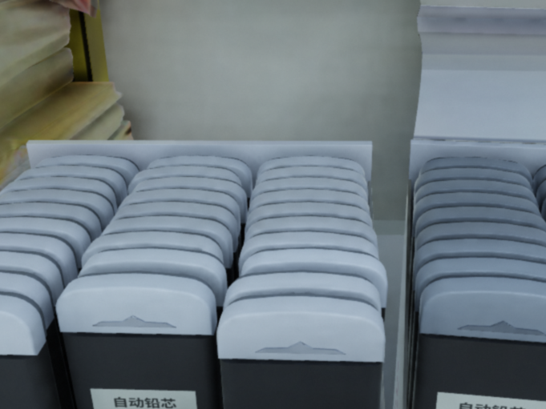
camera depth of the spot at (180, 297):
13.7 cm.
depth separation the spot at (136, 166) to the spot at (18, 79):
6.5 cm.
distance the spot at (258, 18) to the spot at (313, 222):
24.2 cm.
range to the spot at (258, 18):
37.7 cm.
further back: the spot at (446, 255) or the spot at (113, 134):
The spot at (113, 134).
